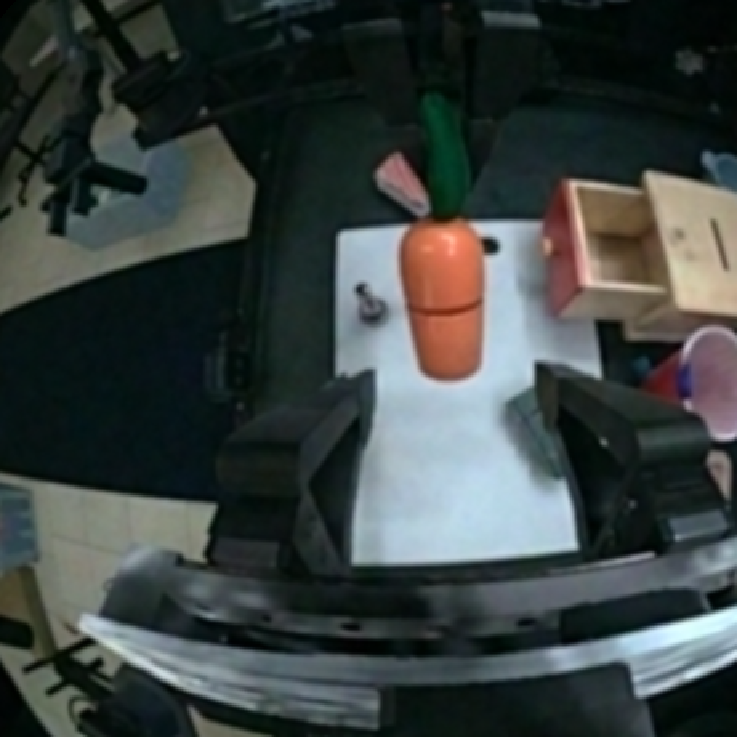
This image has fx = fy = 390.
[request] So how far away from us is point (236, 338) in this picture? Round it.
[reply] about 43 cm
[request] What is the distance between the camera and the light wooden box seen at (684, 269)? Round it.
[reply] about 25 cm
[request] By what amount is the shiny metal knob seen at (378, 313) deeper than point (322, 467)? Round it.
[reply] about 26 cm
